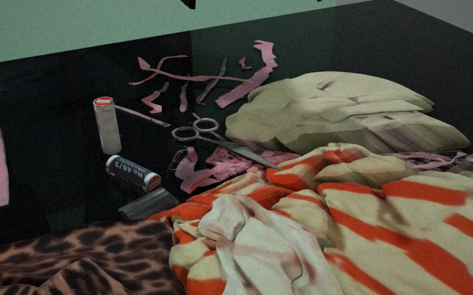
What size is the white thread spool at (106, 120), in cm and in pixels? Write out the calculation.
Real size ~ 6.2 cm
Opposite edges: (102, 97), (113, 154)
Size in pixels = sqrt((113 - 102)**2 + (154 - 97)**2) = 58 px
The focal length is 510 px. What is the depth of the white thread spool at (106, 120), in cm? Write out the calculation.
Distance from the camera = focal length * real size / size in pixels = 510 * 6.2 / 58 = 54.5 cm
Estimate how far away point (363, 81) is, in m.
0.657
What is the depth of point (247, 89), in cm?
66.5
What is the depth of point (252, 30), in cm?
84.4
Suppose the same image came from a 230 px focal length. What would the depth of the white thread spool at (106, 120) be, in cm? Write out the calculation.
Distance from the camera = focal length * real size / size in pixels = 230 * 6.2 / 58 = 24.6 cm
